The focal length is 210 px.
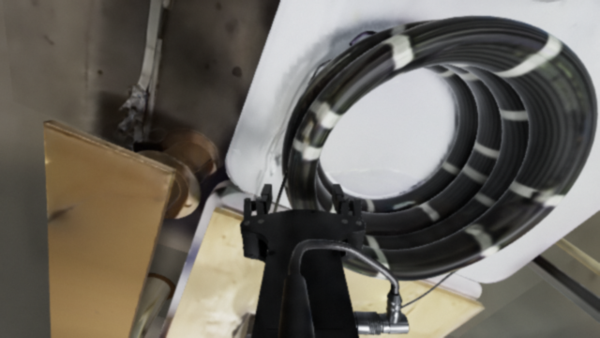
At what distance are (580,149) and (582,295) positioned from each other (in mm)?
515

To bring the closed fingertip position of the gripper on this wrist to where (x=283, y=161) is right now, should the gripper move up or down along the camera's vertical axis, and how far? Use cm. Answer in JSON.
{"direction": "up", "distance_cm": 3.3}

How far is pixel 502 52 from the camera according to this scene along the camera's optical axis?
0.529 feet

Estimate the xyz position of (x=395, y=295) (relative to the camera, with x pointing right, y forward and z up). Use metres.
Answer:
(0.042, 0.093, -0.056)

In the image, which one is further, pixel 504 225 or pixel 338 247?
pixel 504 225

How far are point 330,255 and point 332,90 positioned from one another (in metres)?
0.130

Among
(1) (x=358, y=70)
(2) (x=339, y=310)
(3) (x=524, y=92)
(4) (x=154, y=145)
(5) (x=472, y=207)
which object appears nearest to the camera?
(2) (x=339, y=310)

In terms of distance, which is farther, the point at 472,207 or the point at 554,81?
the point at 472,207

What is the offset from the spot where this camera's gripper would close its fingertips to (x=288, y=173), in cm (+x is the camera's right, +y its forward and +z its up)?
(-1.4, 0.8, 2.0)

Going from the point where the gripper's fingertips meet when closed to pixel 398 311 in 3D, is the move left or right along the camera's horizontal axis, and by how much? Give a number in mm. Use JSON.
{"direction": "right", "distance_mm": 42}

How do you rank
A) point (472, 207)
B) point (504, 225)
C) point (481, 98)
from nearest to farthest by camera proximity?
point (504, 225) → point (481, 98) → point (472, 207)

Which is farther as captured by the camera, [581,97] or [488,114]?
[488,114]

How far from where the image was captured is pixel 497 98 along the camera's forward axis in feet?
0.778

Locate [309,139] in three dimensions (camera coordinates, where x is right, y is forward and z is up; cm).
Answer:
(0.9, 19.0, 2.7)

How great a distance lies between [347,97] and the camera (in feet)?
0.564

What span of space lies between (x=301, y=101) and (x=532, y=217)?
11.22 inches

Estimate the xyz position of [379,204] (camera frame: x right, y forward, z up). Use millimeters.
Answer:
(154, 404, -68)

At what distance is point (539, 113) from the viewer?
0.650 ft

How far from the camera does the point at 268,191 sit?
0.198 metres

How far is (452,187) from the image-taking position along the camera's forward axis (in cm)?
34.4

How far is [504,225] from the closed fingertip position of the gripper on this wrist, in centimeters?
24.8

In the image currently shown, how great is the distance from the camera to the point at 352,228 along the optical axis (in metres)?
0.142

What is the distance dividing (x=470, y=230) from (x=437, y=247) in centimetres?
4.6

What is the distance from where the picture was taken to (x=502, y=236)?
247 millimetres

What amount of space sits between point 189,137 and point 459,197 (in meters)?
1.183

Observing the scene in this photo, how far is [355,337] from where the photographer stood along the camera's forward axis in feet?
0.267

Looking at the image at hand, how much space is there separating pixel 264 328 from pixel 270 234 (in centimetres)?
5.7
